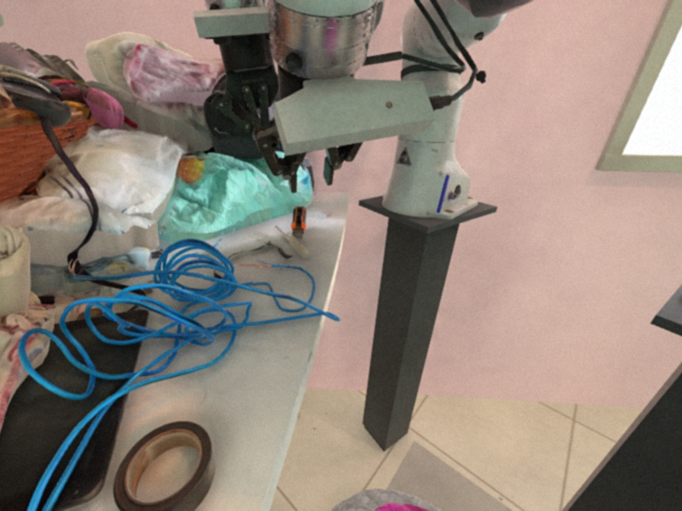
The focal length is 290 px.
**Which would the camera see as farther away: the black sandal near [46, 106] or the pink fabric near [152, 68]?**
pink fabric

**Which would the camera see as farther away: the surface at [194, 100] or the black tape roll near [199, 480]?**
surface at [194, 100]

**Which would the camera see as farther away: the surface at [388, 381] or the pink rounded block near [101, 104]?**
surface at [388, 381]

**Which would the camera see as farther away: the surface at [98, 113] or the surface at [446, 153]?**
surface at [446, 153]

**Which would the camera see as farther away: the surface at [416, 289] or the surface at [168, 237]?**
surface at [416, 289]

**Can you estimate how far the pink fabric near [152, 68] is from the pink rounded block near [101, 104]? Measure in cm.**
11.6

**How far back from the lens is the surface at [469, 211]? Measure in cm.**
65.0

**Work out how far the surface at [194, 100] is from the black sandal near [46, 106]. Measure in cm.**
26.3

